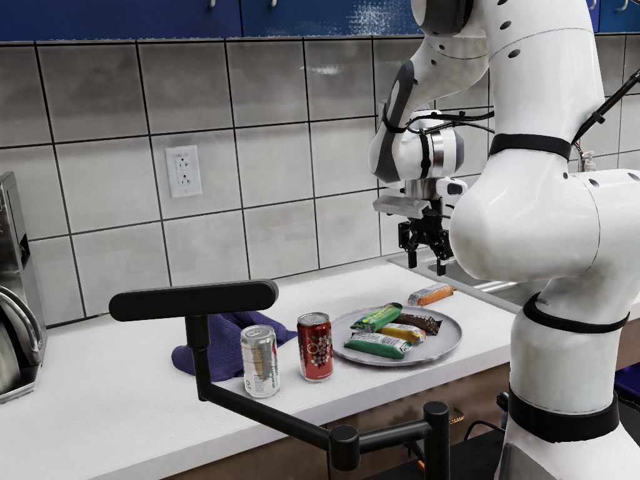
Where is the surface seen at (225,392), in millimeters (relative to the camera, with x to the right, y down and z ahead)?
(-98, 158, 569)

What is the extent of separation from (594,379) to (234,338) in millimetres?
578

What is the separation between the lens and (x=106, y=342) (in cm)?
114.0

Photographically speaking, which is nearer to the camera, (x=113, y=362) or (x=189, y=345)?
(x=189, y=345)

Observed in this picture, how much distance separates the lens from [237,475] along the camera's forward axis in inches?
33.41

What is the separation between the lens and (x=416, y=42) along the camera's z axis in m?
1.520

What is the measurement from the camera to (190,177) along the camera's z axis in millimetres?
1314

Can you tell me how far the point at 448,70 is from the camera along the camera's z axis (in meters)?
0.845

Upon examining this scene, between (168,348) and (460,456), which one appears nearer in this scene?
(460,456)

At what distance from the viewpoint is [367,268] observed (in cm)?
151.2

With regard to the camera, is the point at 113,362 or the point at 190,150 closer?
the point at 113,362

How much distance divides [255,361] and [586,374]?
1.564 feet

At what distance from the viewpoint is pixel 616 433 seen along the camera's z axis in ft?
1.961

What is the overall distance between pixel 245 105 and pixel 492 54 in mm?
837

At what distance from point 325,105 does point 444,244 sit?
52.6 cm

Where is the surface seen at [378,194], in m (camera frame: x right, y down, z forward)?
(0.167, -0.131, 1.564)

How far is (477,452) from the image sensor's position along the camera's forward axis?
81.7 centimetres

